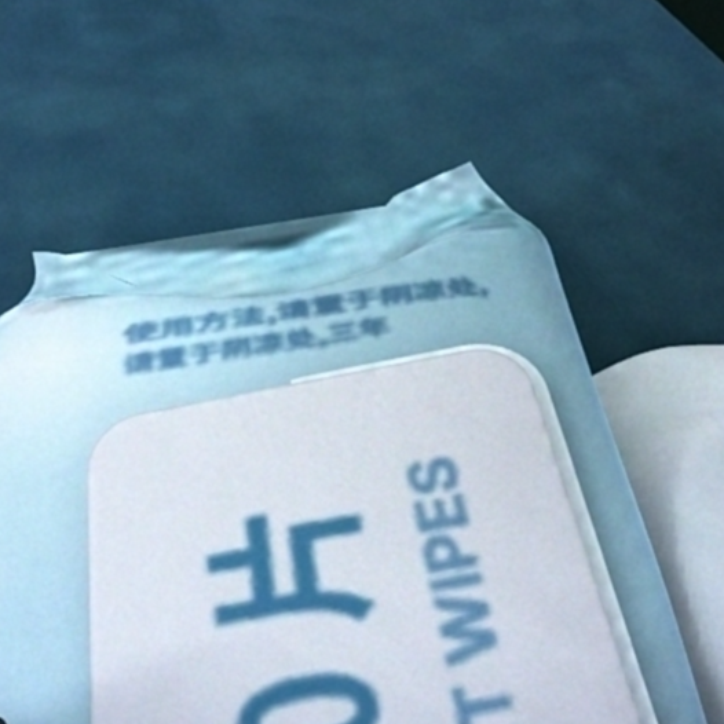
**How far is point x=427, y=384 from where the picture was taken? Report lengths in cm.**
Roughly 14.2 centimetres.

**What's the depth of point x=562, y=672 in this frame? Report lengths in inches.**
Roughly 4.6 inches.

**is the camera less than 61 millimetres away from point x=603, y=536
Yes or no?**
No.

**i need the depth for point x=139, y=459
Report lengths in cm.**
Roughly 14.0 centimetres.

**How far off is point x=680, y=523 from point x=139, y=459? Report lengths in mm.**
Roughly 85 millimetres.

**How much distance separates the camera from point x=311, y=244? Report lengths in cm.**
Roughly 18.7 centimetres.

